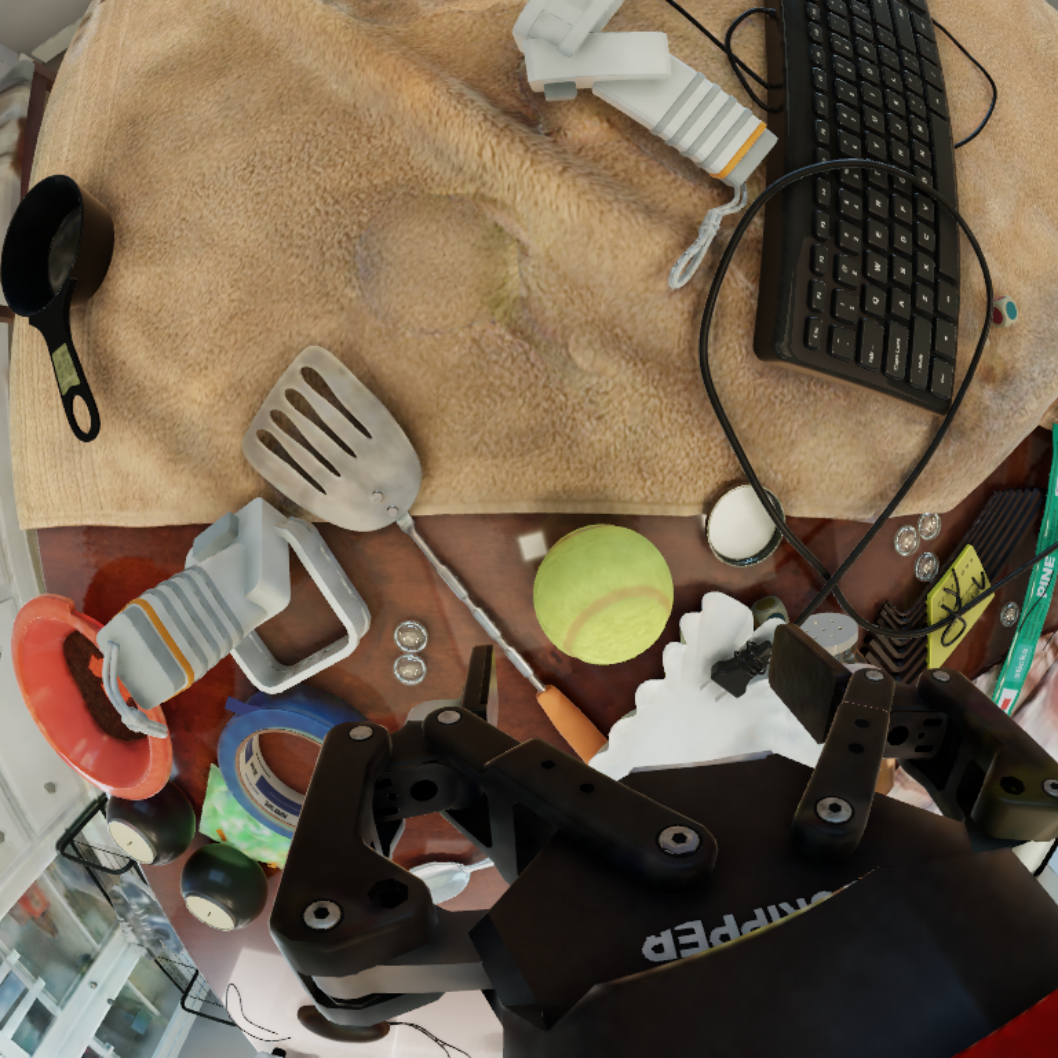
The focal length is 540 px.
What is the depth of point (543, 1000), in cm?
4.6
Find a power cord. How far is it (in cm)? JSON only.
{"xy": [721, 415], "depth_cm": 23.8}
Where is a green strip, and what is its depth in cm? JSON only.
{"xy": [1042, 595], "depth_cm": 24.0}
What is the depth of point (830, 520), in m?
0.264
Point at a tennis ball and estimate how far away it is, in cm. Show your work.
Position in the image: (599, 566)
Edge pixels: (533, 594), (673, 594)
Size in pixels = 673 - 533 = 140 px
True size ~ 6.1 cm
Depth = focal length * true size / size in pixels = 540 * 6.1 / 140 = 23.5 cm
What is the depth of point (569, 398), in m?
0.247
